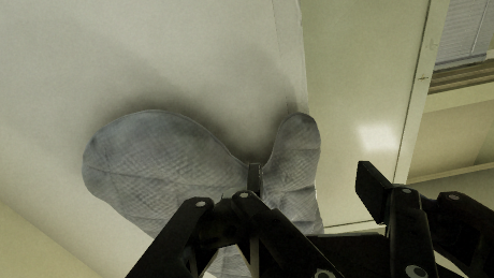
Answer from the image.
1. in my own camera frame should I move up or down so I'm pointing straight at the spot at (107, 61)
Use a full sentence.
For pointing at the spot at (107, 61), the required shift in the wrist image is up.
2. Estimate the distance between the fingertips and the spot at (68, 162). (in cm) No need to be exact. Use a full sentence.
The Euclidean distance from the gripper fingertips to the spot at (68, 162) is 23 cm.
3. Left of the end effector or right of it, where's the spot at (107, 61)? Use a full sentence.
With the gripper as reference, the spot at (107, 61) sits to the left.
4. Along the tool's pointing axis, how far past the tip is the spot at (107, 61)? (in cm) No need to be exact. Use a full sentence.
In the pointing direction, the distance still to close between the jaws and the spot at (107, 61) is 6 cm.
